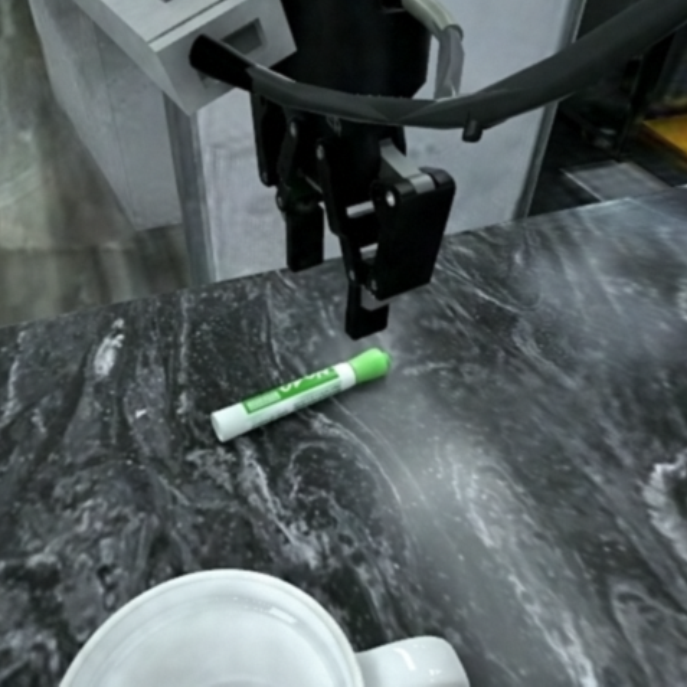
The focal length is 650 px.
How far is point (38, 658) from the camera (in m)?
0.29
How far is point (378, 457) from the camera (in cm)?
38.4
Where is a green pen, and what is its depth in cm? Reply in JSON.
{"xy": [272, 405], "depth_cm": 39.0}
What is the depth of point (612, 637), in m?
0.31
